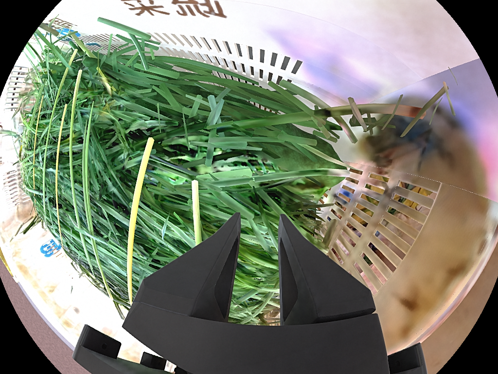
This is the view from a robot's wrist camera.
the long yellow strip at (144, 164) from gripper fingertips - 11 cm.
fingertip-to-long plant stalk at (196, 197) lateral offset - 5 cm to the left.
gripper tip distance to the spot at (139, 241) - 15 cm.
